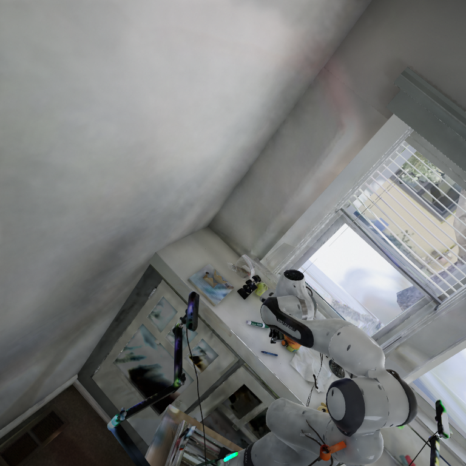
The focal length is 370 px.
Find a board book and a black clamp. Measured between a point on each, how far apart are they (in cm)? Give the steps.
Board book: pixel (199, 282), depth ~ 155.3 cm
Black clamp: pixel (248, 288), depth ~ 167.6 cm
Offset across the image ~ 21.7 cm
Depth offset = 167.6 - 155.3 = 12.3 cm
Total distance = sqrt(offset across the image**2 + depth offset**2) = sqrt(21.7**2 + 12.3**2) = 24.9 cm
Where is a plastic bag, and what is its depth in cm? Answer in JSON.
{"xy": [246, 267], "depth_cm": 173.1}
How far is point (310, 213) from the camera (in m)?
1.673
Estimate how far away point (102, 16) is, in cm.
53.3
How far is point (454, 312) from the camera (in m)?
1.521
